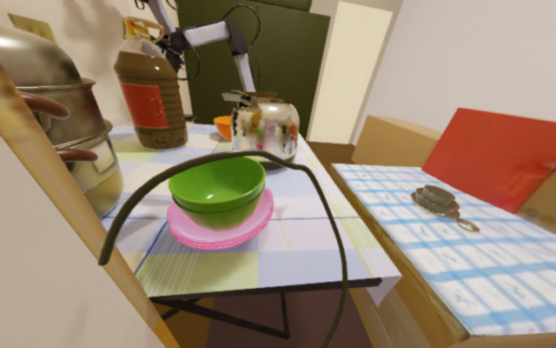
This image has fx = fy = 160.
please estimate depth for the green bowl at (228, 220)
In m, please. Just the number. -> 0.236
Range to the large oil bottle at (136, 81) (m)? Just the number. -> 0.453
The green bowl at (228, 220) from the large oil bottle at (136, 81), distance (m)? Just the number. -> 0.508
